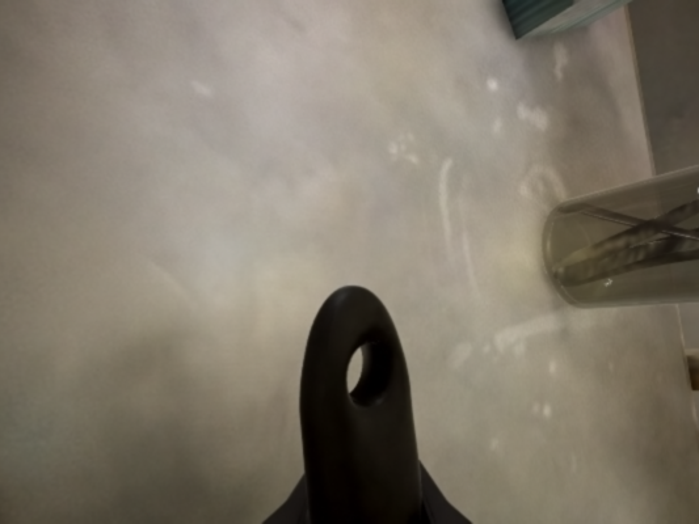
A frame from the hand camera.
Q1. So how far away from us is the black pot at 352,476 in this picture? No need to be exact.
A1. 0.12 meters.

Q2. In this picture, how far from the camera is the clear glass cutlery jar at 586,236? No need to be exact.
A2. 0.29 meters.

Q3. 0.4 meters — is the spot at pixel 196,34 closer than that to the camera? (Y/N)
A3. Y.

Q4. Who is nearer to the camera, the spot at pixel 121,189 or the spot at pixel 694,503?
A4. The spot at pixel 121,189.

Q5. camera to the spot at pixel 441,398 distance pls
No need to be exact.
A5. 0.26 meters.

Q6. At what distance from the camera does the spot at pixel 146,29 appear? No need to be exact.
A6. 0.20 meters.

Q7. Depth to the spot at pixel 70,32, please. No need to be exact.
A7. 0.19 meters.

